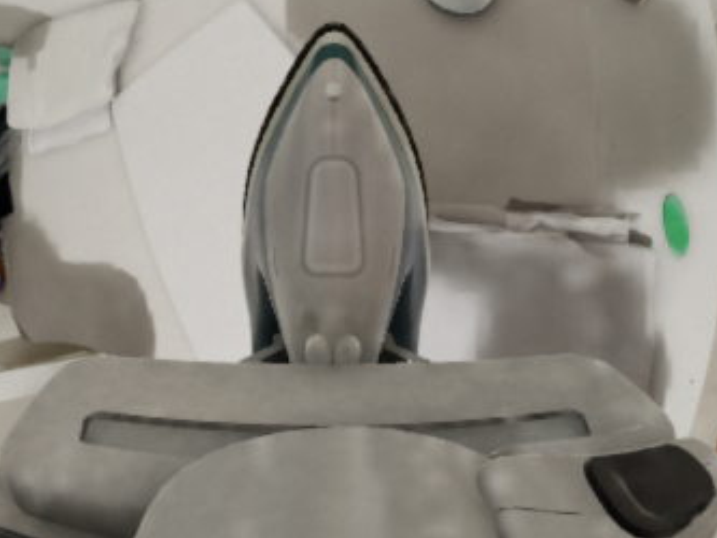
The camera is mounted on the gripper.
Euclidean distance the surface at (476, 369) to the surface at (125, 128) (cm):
58.3
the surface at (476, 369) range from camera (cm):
14.0
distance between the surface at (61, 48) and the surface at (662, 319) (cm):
87.3
